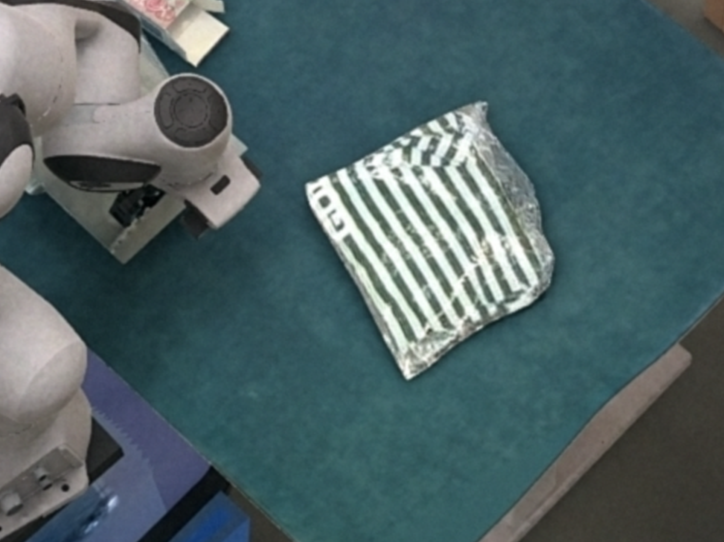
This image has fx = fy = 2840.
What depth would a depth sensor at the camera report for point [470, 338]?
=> ~2.94 metres
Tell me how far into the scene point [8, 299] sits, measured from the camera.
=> ~2.55 metres
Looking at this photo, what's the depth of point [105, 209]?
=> ~2.95 metres
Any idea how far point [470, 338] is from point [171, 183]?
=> ~0.39 metres
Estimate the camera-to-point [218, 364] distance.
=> ~2.95 metres
